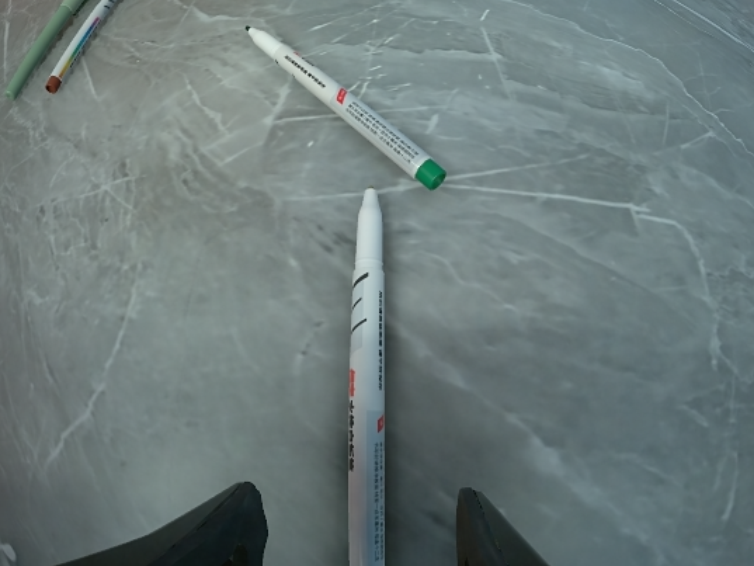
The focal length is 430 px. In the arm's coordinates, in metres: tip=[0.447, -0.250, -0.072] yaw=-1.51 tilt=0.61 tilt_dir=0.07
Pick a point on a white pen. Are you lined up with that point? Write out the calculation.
White pen: at (360, 415)
Where the gripper would land if lowered straight down: (366, 498)
Offset right in the picture ≈ -0.002 m
Offset up in the picture ≈ 0.024 m
Picture right, in the arm's axes = (cos(yaw), sin(yaw)) = (cos(-1.51), sin(-1.51)) = (0.061, -0.998)
Picture up, in the arm's axes = (-sin(yaw), cos(yaw)) = (0.998, 0.061)
Move = offset right * picture right + offset up * picture up = -0.002 * (0.061, -0.998) + 0.024 * (0.998, 0.061) = (0.024, 0.003) m
Goal = tip + move = (0.447, -0.250) + (0.024, 0.003) = (0.471, -0.247) m
Distance to move = sqrt(0.024^2 + 0.003^2) = 0.024 m
Lined up (within 0.02 m)? 0.024 >= 0.02, so no
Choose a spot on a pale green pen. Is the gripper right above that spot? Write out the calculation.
Pale green pen: at (23, 70)
Where the gripper would land if lowered straight down: (366, 498)
Offset right in the picture ≈ -0.241 m
Offset up in the picture ≈ 0.196 m
Picture right, in the arm's axes = (cos(yaw), sin(yaw)) = (cos(-1.51), sin(-1.51)) = (0.061, -0.998)
Picture up, in the arm's axes = (-sin(yaw), cos(yaw)) = (0.998, 0.061)
Move = offset right * picture right + offset up * picture up = -0.241 * (0.061, -0.998) + 0.196 * (0.998, 0.061) = (0.181, 0.252) m
Goal = tip + move = (0.447, -0.250) + (0.181, 0.252) = (0.628, 0.002) m
Distance to move = sqrt(0.181^2 + 0.252^2) = 0.310 m
Lined up (within 0.02 m)? 0.310 >= 0.02, so no
